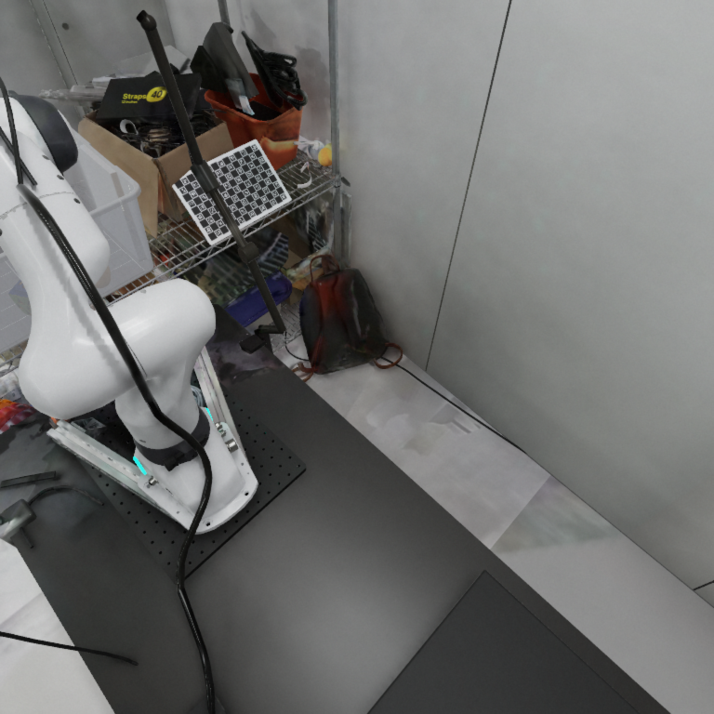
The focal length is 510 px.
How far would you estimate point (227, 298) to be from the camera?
1800 mm

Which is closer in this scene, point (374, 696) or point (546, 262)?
point (374, 696)

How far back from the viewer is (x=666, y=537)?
155.6 cm

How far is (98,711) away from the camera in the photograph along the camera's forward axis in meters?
1.382

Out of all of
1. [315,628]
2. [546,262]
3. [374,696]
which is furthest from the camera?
[546,262]

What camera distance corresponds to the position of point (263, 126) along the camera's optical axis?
4.902 ft

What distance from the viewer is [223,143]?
57.69 inches

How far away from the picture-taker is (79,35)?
1874 mm

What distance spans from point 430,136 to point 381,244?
19.54 inches

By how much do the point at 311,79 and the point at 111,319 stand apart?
4.436ft

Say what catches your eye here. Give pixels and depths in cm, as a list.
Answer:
- rucksack (346, 342): 193.8 cm

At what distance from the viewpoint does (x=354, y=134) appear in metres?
1.597

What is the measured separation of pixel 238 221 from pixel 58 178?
0.859m

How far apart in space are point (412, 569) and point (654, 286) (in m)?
0.807

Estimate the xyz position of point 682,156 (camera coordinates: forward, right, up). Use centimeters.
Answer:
(95.0, 60.5, 37.2)

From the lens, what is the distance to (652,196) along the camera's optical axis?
103.1 cm

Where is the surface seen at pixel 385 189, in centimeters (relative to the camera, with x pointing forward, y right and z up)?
(163.3, 9.0, 53.6)

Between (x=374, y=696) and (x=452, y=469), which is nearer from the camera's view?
(x=374, y=696)
